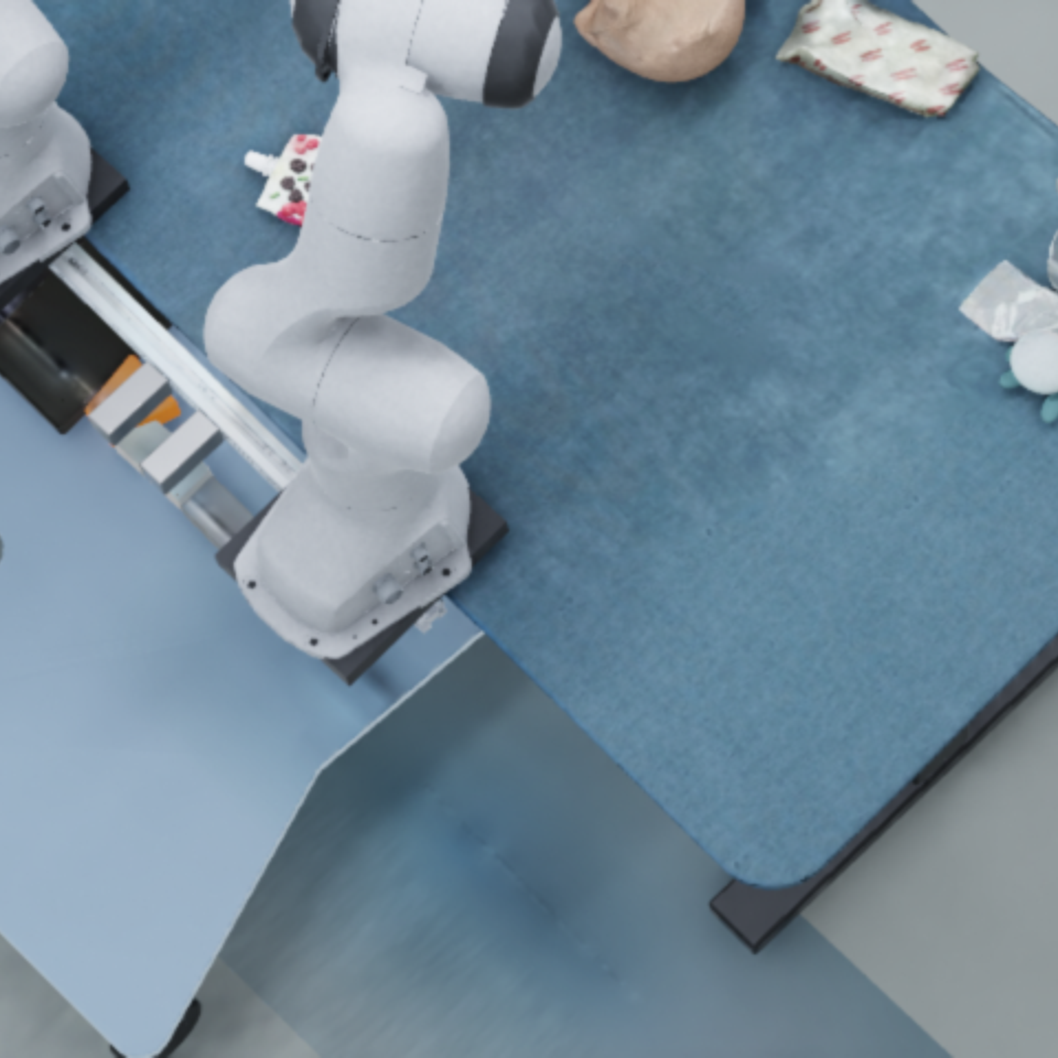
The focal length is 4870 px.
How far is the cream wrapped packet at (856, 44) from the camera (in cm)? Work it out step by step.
Actual span: about 17.5 cm
Opposite edges: (795, 18), (964, 90)
Span in the image = sqrt((964 - 795)^2 + (90 - 18)^2) = 184 px
Distance from the camera = focal length * actual span / span in the image = 4870 * 17.5 / 184 = 463.2 cm
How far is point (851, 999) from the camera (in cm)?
500.0
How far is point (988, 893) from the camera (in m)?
5.034
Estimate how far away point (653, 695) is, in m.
4.339
